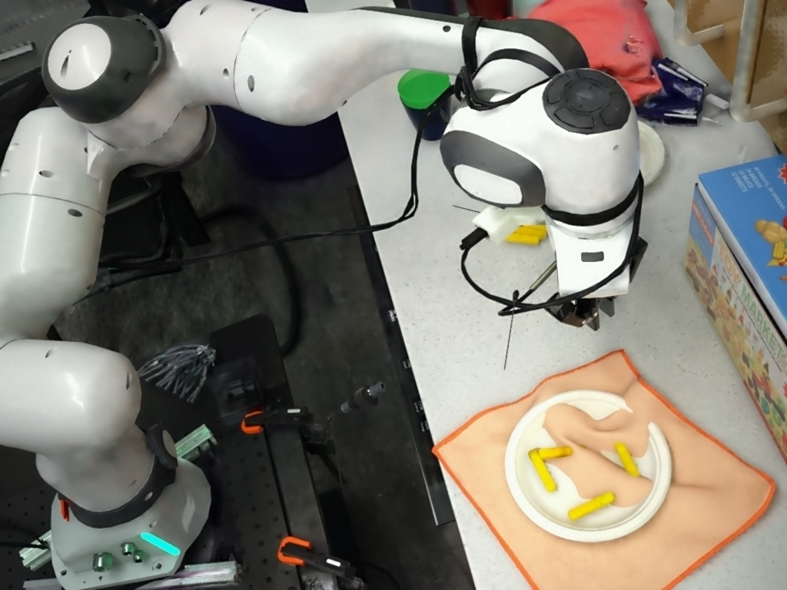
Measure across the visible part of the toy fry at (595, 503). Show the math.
Real size ≈ 5.4 cm
Opposite edges: (568, 517), (613, 495)
Apparent size = √((613 - 568)² + (517 - 495)²) = 50 px
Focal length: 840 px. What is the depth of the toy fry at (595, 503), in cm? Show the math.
Depth = focal length × real size / apparent size = 840 × 5.4 / 50 = 90.7 cm
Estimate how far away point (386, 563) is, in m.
1.829
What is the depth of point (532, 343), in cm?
105.6
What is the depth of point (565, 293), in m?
0.777
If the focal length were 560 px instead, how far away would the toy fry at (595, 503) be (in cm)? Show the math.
Depth = focal length × real size / apparent size = 560 × 5.4 / 50 = 60.5 cm
